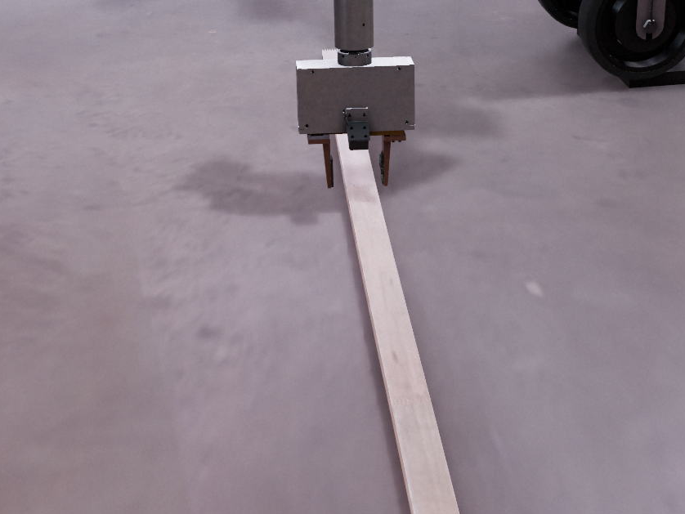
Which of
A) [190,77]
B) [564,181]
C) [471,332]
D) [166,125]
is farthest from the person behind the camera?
[190,77]

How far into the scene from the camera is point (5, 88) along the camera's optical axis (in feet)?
7.577

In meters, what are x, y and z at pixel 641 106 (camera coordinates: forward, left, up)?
(2.182, -0.448, 0.226)

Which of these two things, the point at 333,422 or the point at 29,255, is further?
the point at 29,255

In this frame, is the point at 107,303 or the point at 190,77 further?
the point at 190,77

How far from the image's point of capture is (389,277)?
167.1 centimetres

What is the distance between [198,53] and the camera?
2.440 metres

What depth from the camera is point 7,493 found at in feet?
4.422

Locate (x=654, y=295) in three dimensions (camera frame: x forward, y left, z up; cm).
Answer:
(166.0, -35.6, -4.4)

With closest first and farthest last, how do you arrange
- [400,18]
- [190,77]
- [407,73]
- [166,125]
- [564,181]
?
1. [407,73]
2. [564,181]
3. [166,125]
4. [190,77]
5. [400,18]

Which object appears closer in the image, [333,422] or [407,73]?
[333,422]

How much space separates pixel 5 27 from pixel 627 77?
1104 millimetres

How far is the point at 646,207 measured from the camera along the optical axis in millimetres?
1870

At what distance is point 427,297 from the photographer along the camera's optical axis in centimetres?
166.7

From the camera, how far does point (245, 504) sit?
4.344 ft

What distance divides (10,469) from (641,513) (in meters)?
0.588

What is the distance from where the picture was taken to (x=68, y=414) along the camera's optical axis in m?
1.464

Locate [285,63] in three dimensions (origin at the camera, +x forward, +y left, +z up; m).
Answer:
(2.386, 0.093, 0.317)

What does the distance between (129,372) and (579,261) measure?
0.559 meters

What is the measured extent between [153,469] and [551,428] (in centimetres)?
38.7

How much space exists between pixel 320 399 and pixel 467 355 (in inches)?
6.92

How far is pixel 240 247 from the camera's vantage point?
5.875 feet

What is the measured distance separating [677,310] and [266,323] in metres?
0.460
